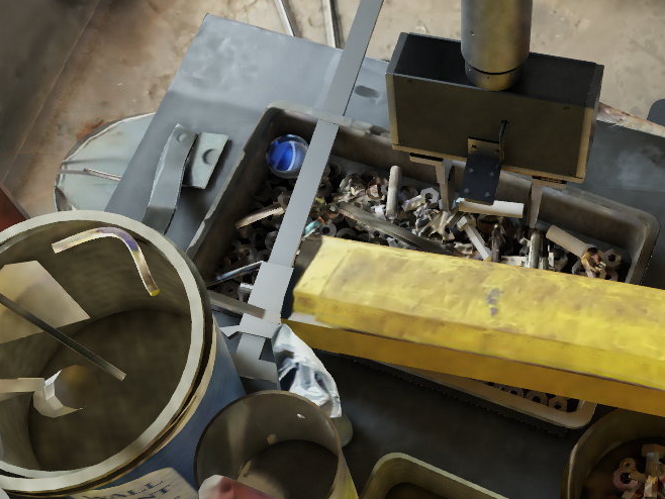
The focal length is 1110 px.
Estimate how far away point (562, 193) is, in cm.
93.0
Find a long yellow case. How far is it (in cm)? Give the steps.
Position in the image: (533, 326)
Opposite edges: (503, 383), (526, 266)
Apparent size = sqrt((526 - 503)**2 + (383 - 266)**2) = 119 px
Physical size ~ 8.9 cm
Depth = focal length * physical size / apparent size = 1110 * 8.9 / 119 = 83.0 cm
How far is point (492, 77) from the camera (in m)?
0.772
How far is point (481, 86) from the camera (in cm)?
78.3
